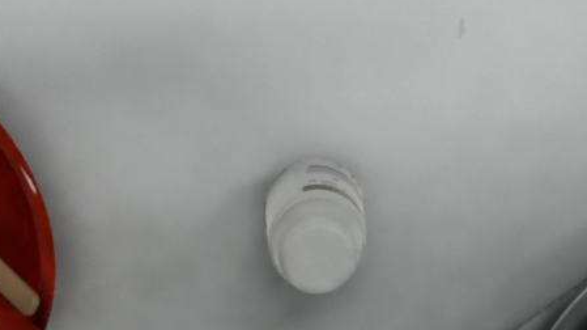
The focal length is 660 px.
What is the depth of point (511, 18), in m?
0.278
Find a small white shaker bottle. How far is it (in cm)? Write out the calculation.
Pixel: (306, 244)
Opposite edges: (266, 228), (364, 223)
Size in the image = √((364 - 266)² + (228 - 223)²) = 98 px
Physical size ≈ 3.6 cm
Distance = focal length · physical size / size in the image = 660 · 3.6 / 98 = 24.2 cm
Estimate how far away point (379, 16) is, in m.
0.278
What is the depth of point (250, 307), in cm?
30.9
